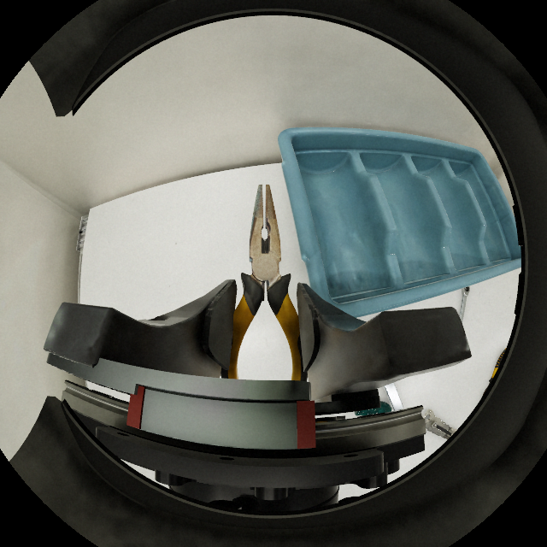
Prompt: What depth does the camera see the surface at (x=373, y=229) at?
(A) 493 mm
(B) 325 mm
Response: B

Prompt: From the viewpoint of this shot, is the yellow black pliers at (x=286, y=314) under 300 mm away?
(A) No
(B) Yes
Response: B

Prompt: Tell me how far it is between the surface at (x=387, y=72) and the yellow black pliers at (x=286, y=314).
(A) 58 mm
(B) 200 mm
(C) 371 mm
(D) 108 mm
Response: C

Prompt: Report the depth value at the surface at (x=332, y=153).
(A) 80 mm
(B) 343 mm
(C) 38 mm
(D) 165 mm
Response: B

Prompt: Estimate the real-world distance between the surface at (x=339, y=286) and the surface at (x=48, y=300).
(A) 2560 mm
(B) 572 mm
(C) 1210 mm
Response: B

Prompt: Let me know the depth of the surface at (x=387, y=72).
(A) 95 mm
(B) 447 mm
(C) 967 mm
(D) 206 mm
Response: D

